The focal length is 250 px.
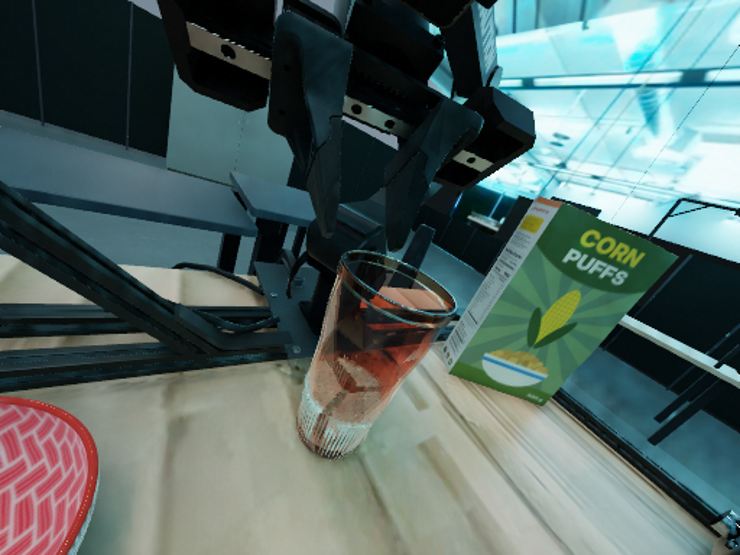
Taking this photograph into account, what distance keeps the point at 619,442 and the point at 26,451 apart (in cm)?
60.4

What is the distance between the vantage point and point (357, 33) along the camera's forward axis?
0.119 m

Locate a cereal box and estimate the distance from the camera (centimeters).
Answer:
(515, 344), 35.3 centimeters

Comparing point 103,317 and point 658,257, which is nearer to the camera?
point 103,317

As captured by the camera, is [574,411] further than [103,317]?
Yes

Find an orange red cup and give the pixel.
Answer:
(369, 311)

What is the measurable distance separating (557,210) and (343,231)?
24.3 centimetres

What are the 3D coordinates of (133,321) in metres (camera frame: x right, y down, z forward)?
(-0.172, 0.032, 0.184)

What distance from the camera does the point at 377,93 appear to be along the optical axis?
13.6 cm

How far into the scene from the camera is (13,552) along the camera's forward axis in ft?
0.373

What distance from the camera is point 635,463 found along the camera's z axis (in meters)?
0.353

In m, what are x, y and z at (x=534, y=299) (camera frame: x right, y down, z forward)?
(0.211, 0.029, 0.326)

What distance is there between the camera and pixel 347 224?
250 millimetres

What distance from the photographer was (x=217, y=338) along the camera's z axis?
23.1 centimetres

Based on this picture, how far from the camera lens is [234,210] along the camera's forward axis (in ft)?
2.757

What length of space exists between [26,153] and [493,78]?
1038mm

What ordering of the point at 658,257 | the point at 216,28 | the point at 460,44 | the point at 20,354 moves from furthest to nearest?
the point at 658,257, the point at 460,44, the point at 20,354, the point at 216,28

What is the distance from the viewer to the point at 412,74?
0.139m

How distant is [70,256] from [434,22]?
0.234 meters
